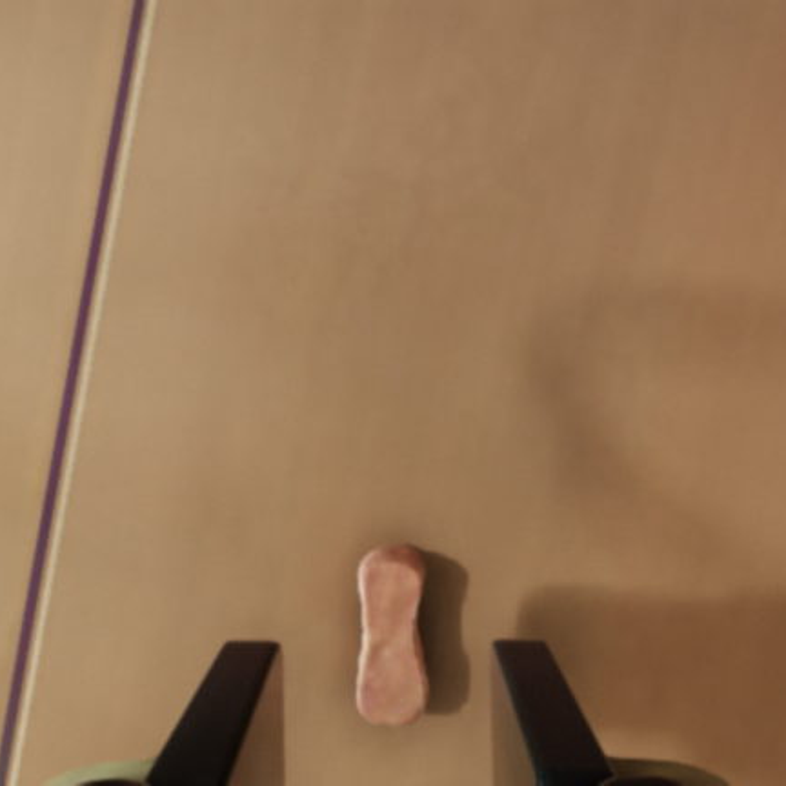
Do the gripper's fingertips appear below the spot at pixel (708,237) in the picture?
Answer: yes
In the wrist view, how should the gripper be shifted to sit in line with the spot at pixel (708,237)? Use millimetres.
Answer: right by 52, up by 62
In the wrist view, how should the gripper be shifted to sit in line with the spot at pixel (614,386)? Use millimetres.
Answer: right by 37, up by 38
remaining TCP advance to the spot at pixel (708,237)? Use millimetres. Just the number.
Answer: 37
